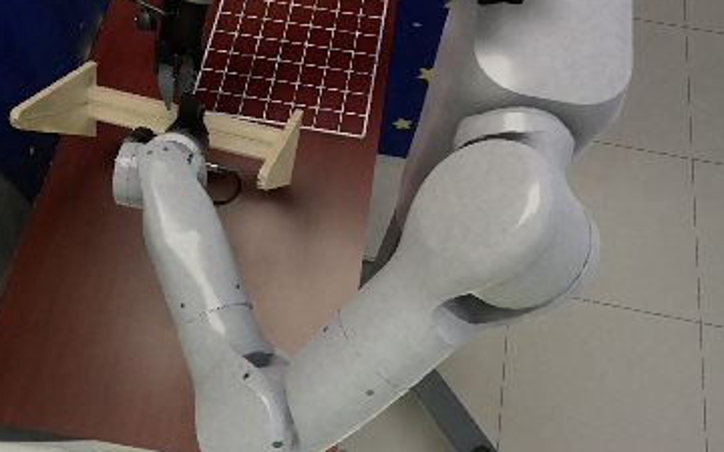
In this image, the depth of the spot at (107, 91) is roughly 0.833 m.
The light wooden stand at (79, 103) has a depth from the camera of 0.825 m.
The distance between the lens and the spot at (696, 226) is 1.902 m.
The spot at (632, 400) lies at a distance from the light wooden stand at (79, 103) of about 1.680 m.
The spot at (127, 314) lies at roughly 0.861 m from the camera.
